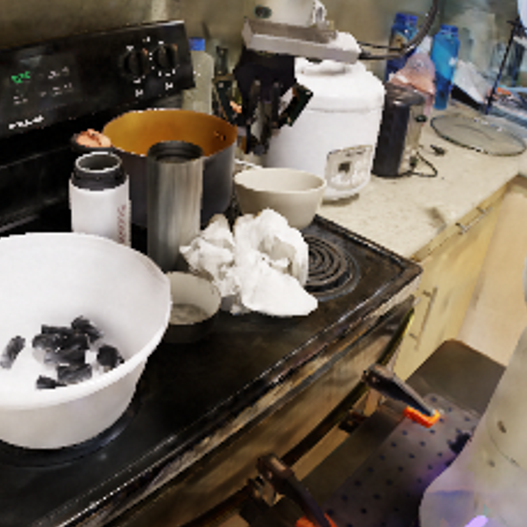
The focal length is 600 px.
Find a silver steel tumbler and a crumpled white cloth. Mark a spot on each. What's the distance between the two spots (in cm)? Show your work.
Silver steel tumbler: at (182, 199), depth ≈ 79.8 cm
Crumpled white cloth: at (231, 261), depth ≈ 83.4 cm
Offset in the image plane ≈ 10.5 cm
Depth offset = 83.4 − 79.8 = 3.6 cm
Distance = √(offset in the image plane² + depth offset²) = √(10.5² + 3.6²) = 11.1 cm
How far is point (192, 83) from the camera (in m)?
1.15
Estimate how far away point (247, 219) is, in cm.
83.3
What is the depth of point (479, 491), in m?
0.45
